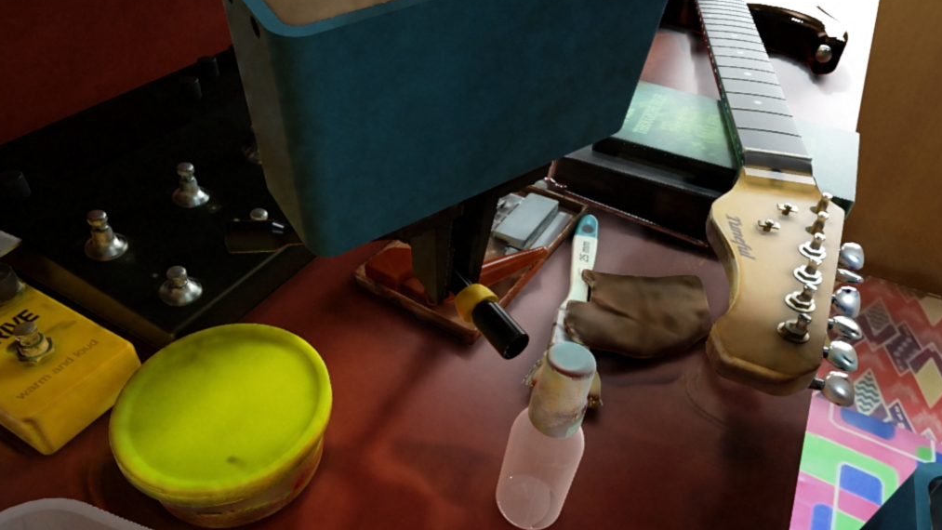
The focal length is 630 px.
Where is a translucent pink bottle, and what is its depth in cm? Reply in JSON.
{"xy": [527, 501], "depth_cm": 27.2}
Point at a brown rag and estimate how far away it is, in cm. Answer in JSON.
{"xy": [661, 324], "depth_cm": 38.3}
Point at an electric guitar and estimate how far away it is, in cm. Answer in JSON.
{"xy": [743, 228], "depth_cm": 36.6}
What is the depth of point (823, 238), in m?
0.341
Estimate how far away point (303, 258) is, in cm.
41.4
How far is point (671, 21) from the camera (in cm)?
80.3
